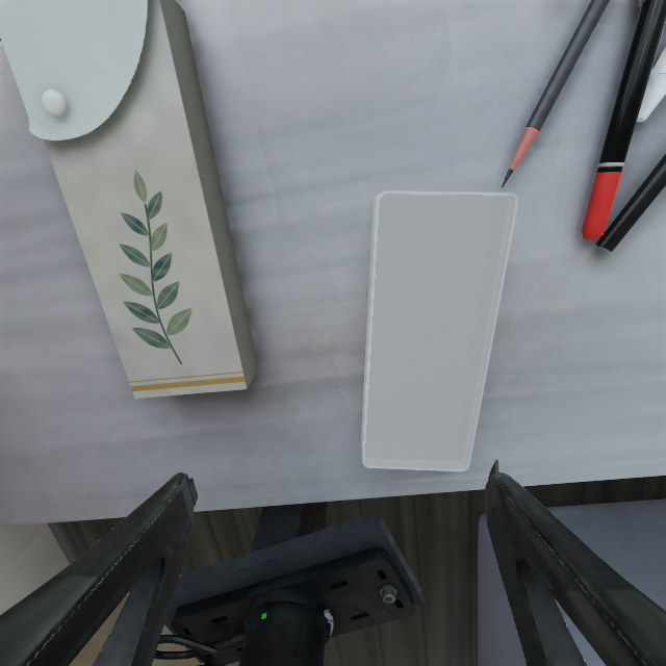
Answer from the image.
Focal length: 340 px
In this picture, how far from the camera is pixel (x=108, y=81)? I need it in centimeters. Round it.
15 cm.

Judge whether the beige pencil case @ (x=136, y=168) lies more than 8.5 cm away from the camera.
Yep.

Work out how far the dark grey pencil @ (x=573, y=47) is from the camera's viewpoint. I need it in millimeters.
158 mm.

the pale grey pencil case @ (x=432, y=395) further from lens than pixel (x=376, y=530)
Nope.

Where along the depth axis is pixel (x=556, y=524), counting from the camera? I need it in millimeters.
74 mm.

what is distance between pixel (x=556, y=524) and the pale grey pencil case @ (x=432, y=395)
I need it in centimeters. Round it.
13 cm.

